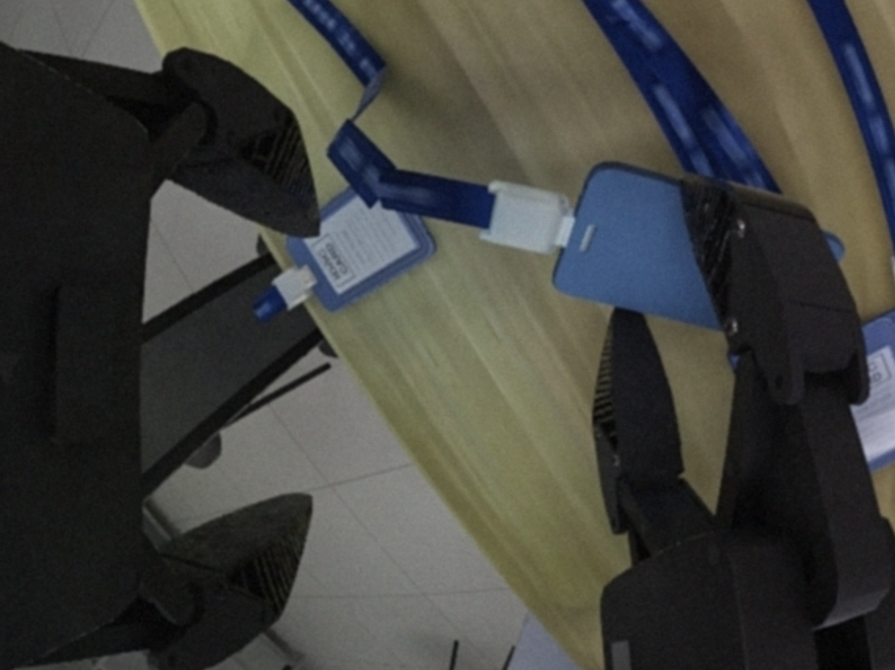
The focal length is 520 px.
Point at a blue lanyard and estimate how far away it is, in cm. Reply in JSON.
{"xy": [836, 10], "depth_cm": 18.4}
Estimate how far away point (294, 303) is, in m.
0.378
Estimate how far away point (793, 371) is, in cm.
9.8
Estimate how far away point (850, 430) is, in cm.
9.9
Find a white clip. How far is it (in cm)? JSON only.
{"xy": [534, 209], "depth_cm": 18.4}
